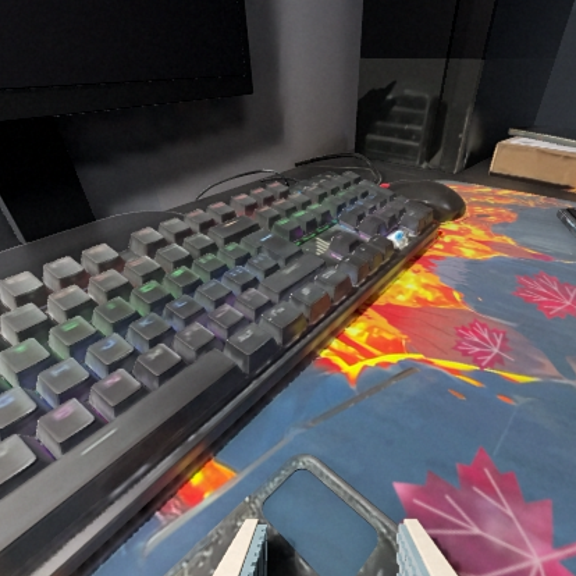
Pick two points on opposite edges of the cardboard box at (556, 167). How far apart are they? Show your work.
Actual size ≈ 5.4 cm
Opposite edges: (552, 187), (561, 144)
Apparent size = sqrt((561 - 552)^2 + (187 - 144)^2) = 44 px
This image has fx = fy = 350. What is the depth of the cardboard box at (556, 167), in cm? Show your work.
Distance = focal length * actual size / apparent size = 350 * 5.4 / 44 = 43.0 cm
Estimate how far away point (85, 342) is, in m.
0.15
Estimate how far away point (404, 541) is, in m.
0.10
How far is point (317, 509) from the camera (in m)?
0.13
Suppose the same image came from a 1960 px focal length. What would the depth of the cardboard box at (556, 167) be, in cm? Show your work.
Distance = focal length * actual size / apparent size = 1960 * 5.4 / 44 = 240.5 cm
